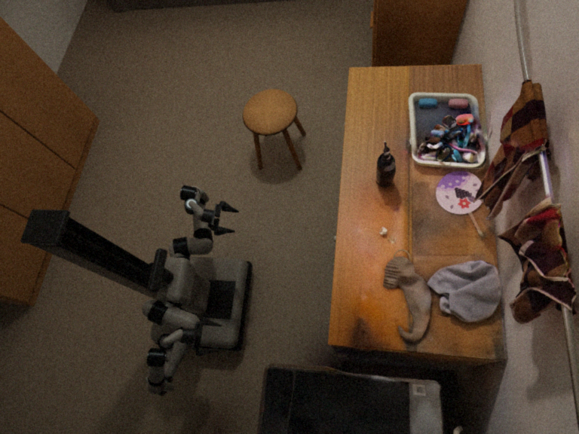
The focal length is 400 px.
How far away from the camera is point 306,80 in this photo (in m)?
2.859

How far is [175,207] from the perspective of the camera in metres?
2.618

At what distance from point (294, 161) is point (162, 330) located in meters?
1.236

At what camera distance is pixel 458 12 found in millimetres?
2062

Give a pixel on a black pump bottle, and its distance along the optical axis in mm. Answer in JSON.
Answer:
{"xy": [381, 173], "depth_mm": 1462}

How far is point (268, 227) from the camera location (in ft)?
8.050

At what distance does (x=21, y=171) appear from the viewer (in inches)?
92.22

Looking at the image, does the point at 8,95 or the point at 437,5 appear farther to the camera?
the point at 8,95

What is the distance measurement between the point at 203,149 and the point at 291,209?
788mm

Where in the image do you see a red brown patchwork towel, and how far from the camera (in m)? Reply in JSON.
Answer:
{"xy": [537, 250], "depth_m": 0.859}

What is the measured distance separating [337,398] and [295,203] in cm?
141.2

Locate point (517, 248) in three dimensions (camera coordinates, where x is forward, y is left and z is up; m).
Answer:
(1.044, -0.593, -0.081)

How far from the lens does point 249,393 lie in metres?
2.097

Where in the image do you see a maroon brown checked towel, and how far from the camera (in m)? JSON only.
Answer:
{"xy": [509, 163], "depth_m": 1.064}

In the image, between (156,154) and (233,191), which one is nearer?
(233,191)

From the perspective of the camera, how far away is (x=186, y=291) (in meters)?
1.765

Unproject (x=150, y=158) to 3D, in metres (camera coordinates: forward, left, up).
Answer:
(2.808, 0.973, 0.409)

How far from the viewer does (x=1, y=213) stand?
2225mm

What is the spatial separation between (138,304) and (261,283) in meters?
0.754

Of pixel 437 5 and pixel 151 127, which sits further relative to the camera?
pixel 151 127

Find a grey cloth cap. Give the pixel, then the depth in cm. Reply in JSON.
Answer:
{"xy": [481, 295], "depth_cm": 127.7}
